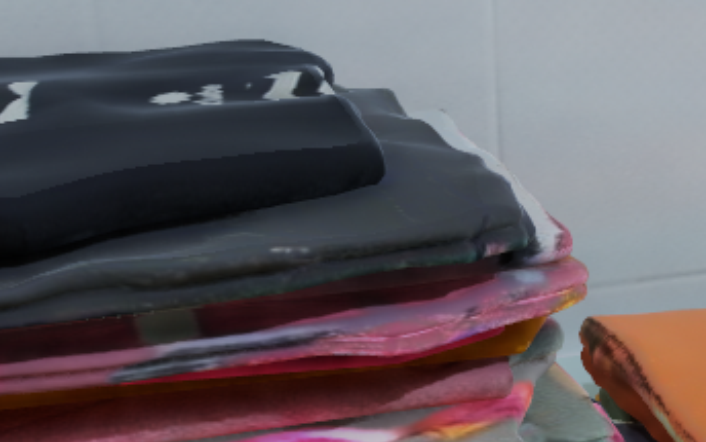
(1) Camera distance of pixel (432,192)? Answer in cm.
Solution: 47
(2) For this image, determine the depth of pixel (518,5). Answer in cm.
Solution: 74
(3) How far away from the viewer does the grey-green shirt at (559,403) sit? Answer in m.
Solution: 0.51
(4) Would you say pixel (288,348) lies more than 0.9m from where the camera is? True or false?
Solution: False.
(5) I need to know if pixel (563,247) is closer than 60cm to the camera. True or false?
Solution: True.
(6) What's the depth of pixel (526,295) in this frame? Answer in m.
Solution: 0.46
